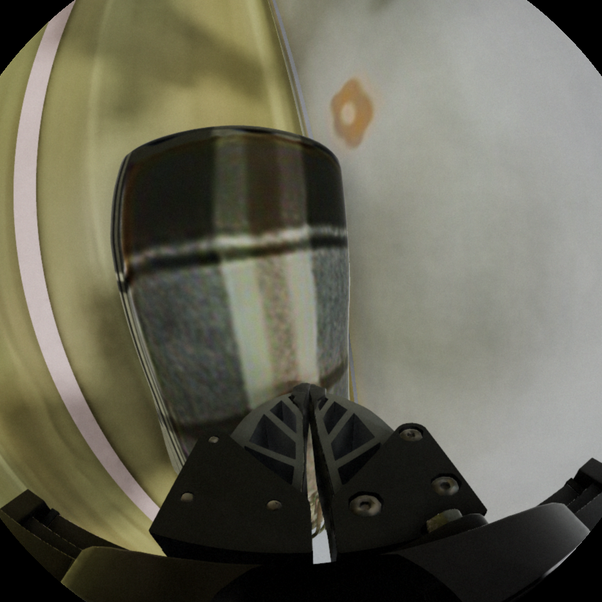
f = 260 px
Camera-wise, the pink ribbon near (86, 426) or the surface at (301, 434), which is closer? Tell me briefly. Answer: The surface at (301, 434) is closer to the camera.
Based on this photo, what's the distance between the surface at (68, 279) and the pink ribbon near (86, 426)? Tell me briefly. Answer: About 9.0 centimetres, straight-line.
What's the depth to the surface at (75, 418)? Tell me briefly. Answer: About 10.3 centimetres.
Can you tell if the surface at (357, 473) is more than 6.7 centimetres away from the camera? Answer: No
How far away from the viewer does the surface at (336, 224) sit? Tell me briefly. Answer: Depth: 12.9 centimetres.
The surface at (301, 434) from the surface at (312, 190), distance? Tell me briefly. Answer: Estimated: 10.1 centimetres.
